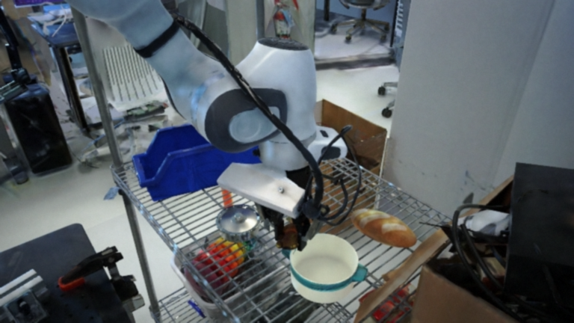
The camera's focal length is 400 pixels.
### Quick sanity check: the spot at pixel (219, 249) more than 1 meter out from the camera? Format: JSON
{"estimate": true}

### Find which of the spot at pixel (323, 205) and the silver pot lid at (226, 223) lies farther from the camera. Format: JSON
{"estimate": "silver pot lid at (226, 223)"}

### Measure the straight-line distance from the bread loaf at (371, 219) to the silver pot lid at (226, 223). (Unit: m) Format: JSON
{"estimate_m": 0.307}

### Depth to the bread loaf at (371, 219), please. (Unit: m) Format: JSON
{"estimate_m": 0.827}

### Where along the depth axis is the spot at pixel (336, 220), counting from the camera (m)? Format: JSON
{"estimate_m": 1.841}

